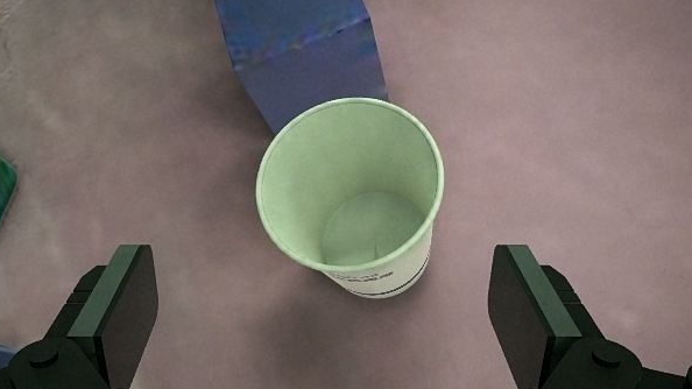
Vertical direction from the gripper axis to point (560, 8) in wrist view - up
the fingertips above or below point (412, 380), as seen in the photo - above
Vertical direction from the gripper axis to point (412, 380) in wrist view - down
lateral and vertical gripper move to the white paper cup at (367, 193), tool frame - right 0.024 meters / down 0.053 meters
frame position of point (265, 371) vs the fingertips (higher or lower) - lower
